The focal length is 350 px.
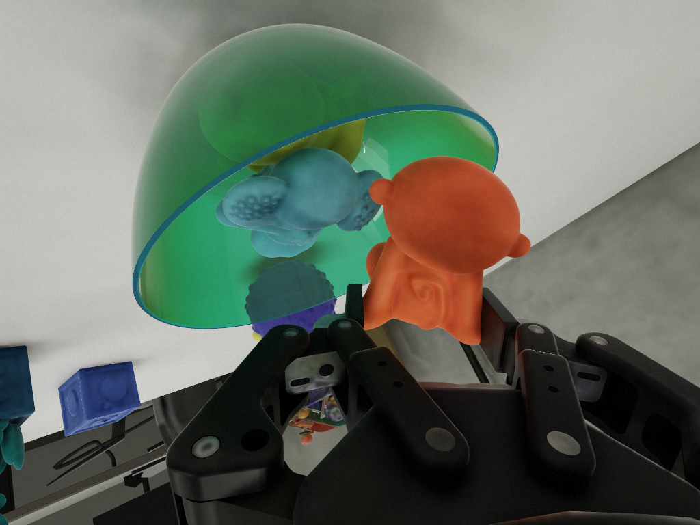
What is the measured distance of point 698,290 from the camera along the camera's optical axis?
700 mm

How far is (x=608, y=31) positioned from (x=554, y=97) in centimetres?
5.3

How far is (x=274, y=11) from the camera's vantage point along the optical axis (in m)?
0.14

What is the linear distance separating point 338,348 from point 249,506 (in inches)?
1.95

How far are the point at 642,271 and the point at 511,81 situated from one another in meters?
0.75

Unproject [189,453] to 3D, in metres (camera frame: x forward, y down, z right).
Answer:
(0.073, 0.040, -0.033)

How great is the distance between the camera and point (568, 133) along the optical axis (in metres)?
0.36

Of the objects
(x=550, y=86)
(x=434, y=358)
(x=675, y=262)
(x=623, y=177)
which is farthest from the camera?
(x=434, y=358)

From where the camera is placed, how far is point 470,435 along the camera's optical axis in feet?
0.27

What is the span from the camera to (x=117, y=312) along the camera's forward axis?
0.971ft

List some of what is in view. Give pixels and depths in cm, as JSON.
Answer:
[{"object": "blue toy", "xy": [279, 204], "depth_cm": 13.8}, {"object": "blue cube", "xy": [107, 385], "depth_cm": 38.1}, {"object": "orange toy", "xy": [416, 267], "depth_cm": 14.6}]

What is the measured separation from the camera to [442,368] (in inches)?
55.21

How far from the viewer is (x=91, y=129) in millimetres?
147

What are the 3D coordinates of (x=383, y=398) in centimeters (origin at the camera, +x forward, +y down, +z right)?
(8.4, 3.2, 0.8)

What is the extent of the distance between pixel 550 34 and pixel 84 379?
49.9cm

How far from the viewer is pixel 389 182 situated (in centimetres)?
12.6

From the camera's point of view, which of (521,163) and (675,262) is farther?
(675,262)

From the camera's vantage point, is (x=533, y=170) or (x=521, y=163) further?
(x=533, y=170)
